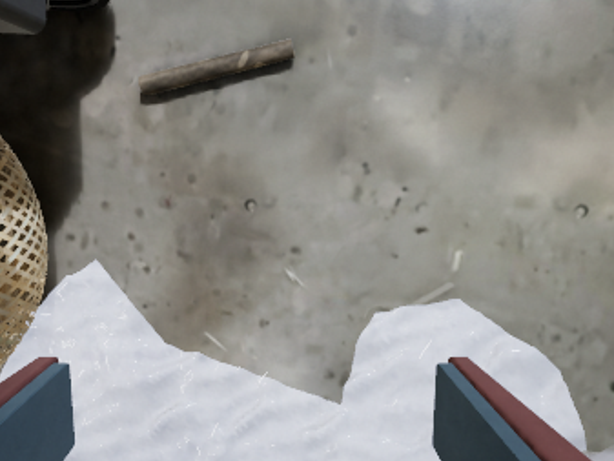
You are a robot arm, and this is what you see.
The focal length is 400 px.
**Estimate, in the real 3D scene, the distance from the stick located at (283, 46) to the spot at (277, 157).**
5.1 inches

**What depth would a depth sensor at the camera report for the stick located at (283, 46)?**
18.1 inches

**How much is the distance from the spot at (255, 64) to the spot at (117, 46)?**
7.1 inches

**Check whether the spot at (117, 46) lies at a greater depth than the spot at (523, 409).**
yes

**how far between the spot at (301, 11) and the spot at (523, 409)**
19.6 inches

